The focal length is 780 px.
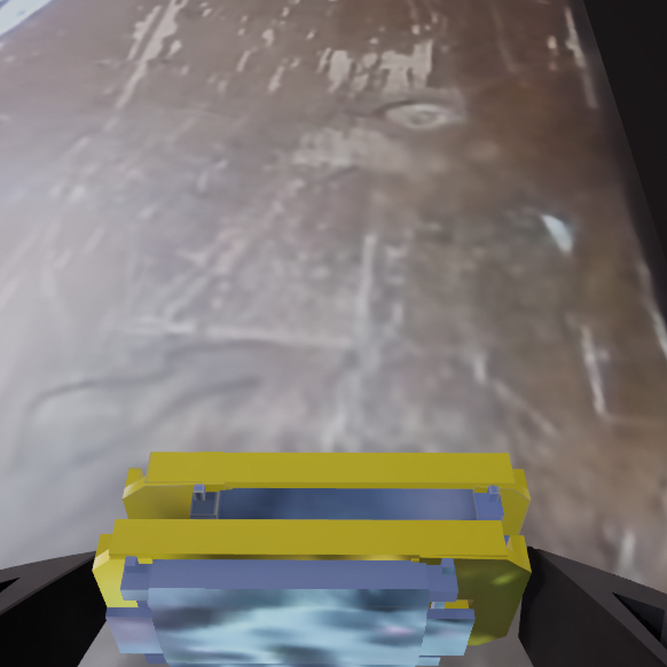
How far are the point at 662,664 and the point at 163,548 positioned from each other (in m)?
0.063

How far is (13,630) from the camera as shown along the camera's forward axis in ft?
0.296

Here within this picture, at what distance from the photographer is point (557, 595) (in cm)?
10.7

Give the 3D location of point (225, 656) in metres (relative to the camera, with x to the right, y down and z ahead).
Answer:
(-0.016, 0.048, 0.113)

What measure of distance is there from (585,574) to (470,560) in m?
0.016

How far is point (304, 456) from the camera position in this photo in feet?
0.386

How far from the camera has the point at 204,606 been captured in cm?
10.3

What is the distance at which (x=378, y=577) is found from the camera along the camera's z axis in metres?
0.105

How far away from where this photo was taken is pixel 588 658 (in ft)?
0.319

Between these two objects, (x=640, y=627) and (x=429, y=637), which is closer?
(x=640, y=627)

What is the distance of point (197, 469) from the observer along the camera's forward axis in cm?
11.6

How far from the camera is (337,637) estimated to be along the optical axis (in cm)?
10.9

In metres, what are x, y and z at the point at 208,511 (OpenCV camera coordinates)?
(-0.018, 0.026, 0.112)

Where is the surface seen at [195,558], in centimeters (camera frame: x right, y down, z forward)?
(-1.9, 3.1, 10.6)

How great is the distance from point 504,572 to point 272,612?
3.3 centimetres

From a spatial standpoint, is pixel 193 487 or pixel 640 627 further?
pixel 193 487

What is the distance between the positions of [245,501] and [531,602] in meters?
0.045

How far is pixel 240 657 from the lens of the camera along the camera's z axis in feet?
0.372

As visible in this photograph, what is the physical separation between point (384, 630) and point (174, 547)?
1.25 inches
